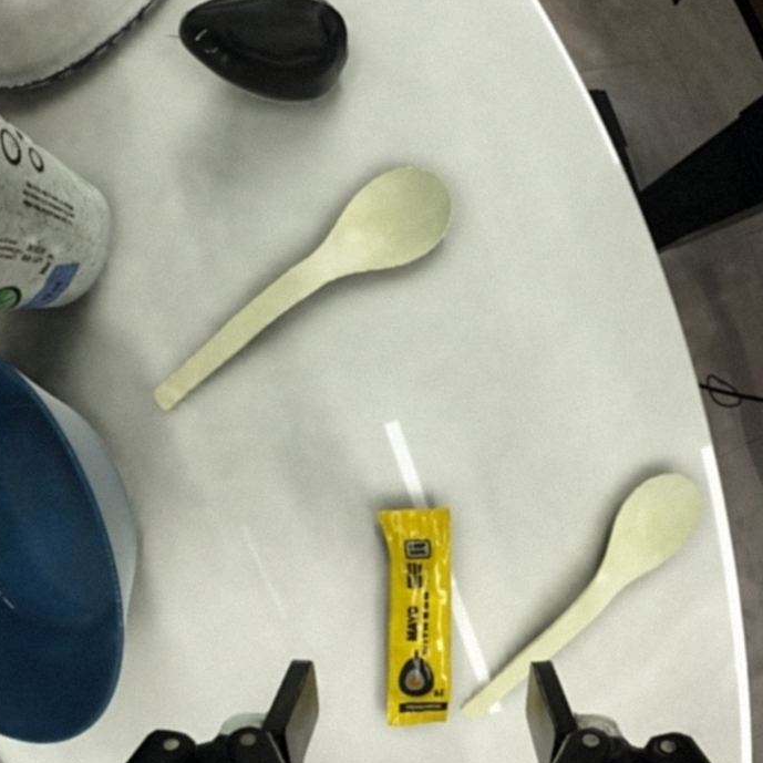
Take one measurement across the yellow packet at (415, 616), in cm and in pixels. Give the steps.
Actual span ≈ 2.6 cm
Edge pixels: (388, 618), (450, 615)
Apparent span = √((450 − 388)² + (618 − 615)²) = 62 px
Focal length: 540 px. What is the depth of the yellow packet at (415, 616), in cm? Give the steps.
Depth = focal length × actual span ÷ apparent span = 540 × 2.6 ÷ 62 = 22.6 cm
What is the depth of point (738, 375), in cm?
106.4
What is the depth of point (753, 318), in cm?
104.1
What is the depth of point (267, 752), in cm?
10.8
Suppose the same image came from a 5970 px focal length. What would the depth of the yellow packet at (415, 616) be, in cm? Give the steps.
Depth = focal length × actual span ÷ apparent span = 5970 × 2.6 ÷ 62 = 250.4 cm
